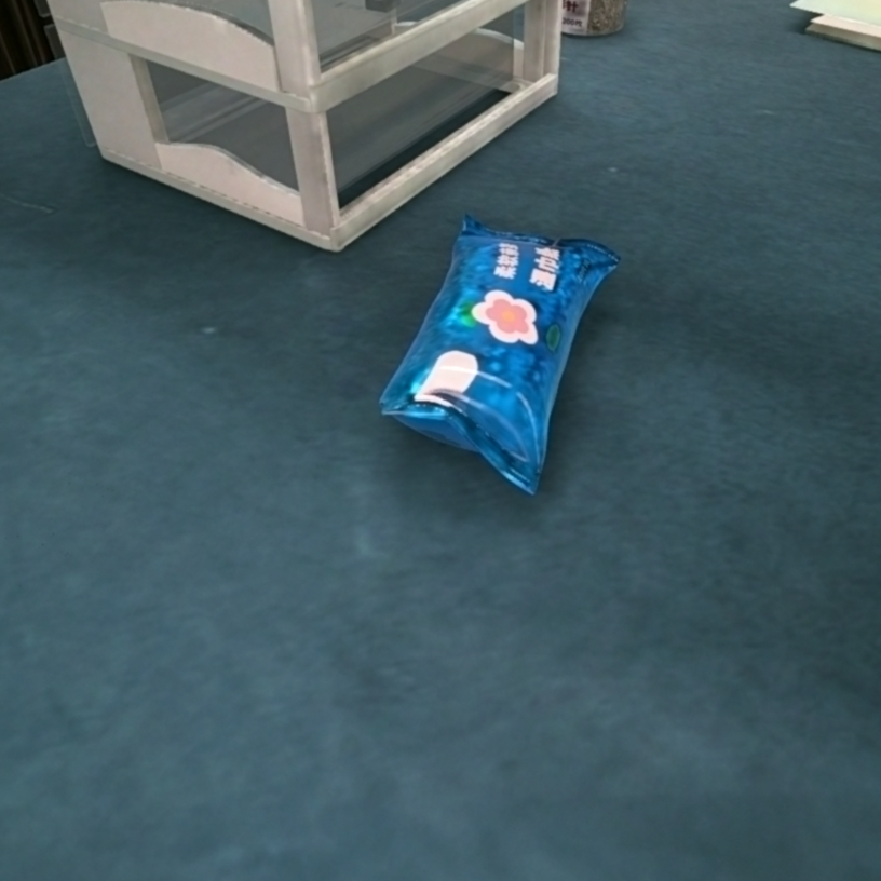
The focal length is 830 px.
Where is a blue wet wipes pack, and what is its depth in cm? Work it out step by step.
Location: (512, 330)
Endpoints: (430, 306), (564, 368)
Span in the image = sqrt((564 - 430)**2 + (368 - 306)**2) = 148 px
Actual span ~ 5.0 cm
Depth = focal length * actual span / span in the image = 830 * 5.0 / 148 = 28.0 cm
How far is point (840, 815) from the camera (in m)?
0.191
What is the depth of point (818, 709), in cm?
21.0
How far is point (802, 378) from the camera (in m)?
0.306
